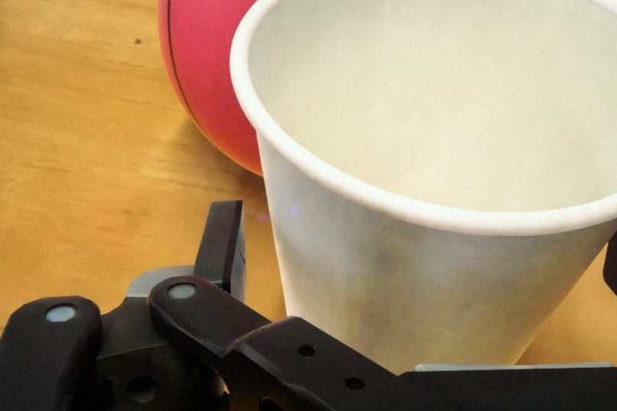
Operator check: the spot at pixel 509,7 left or right of TCP?
=> right
Operator check: the spot at pixel 535,159 left or right of TCP?
=> right
Find the depth of the spot at pixel 535,159. In cm, please. Leave out the unit.
=> 18.0
